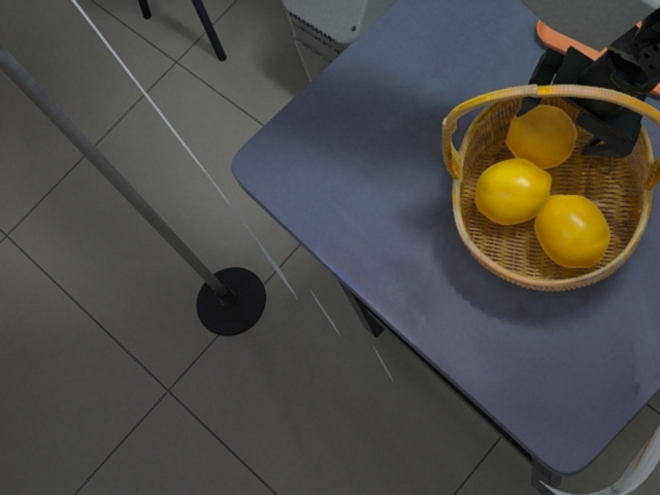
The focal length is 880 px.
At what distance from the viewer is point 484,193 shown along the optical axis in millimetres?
1028

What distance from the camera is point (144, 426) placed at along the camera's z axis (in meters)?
1.868

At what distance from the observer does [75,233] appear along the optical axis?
2089mm

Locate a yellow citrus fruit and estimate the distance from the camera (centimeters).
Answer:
(585, 242), 96.9 centimeters

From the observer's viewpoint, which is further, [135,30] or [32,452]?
[135,30]

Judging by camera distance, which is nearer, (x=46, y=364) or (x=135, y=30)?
(x=46, y=364)

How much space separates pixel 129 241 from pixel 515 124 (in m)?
1.224

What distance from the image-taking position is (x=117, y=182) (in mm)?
1382

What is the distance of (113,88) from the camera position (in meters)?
2.232

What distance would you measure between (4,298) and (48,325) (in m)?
0.144

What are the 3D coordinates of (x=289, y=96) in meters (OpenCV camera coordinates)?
(-0.098, -0.364, 2.114)

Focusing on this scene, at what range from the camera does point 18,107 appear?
89.44 inches

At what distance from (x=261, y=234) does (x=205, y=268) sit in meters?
0.263

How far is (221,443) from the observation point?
5.969 ft

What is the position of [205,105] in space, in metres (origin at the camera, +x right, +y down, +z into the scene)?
(-0.305, -0.348, 2.154)

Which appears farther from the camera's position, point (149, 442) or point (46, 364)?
point (46, 364)

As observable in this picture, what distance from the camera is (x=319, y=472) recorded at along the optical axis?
1.756m

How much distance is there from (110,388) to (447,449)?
2.430 ft
